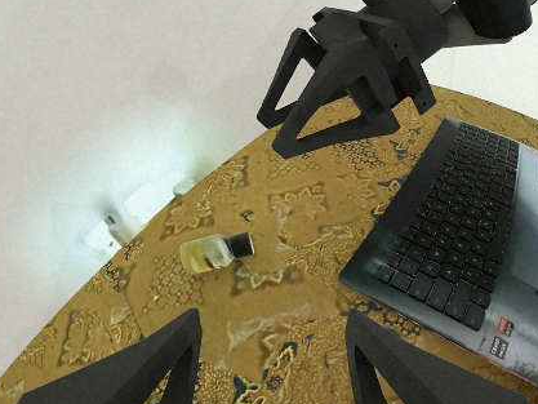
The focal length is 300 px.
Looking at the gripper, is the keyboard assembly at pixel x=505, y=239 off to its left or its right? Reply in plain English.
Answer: I'd say right.
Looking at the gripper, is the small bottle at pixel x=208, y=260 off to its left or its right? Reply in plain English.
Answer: I'd say left.
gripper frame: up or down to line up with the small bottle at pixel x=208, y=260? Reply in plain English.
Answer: Shift down.
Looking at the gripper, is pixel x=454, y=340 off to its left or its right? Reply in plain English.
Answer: I'd say right.
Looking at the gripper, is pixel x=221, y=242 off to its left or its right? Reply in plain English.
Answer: I'd say left.
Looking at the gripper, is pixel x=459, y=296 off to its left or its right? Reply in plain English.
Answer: I'd say right.
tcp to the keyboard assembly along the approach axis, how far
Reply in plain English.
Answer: Roughly 128 mm ahead of the tips.
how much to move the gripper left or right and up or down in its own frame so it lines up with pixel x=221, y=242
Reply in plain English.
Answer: Shift 49 mm left and 43 mm down.
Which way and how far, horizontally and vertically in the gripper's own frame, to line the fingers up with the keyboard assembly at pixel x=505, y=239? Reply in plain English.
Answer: Go 237 mm right and 28 mm down.
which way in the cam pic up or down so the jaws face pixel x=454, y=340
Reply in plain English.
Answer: Nudge it down.
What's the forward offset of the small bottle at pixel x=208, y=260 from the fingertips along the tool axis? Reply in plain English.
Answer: 149 mm forward.
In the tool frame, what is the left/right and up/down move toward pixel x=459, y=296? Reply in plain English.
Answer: Move 159 mm right and 61 mm down.
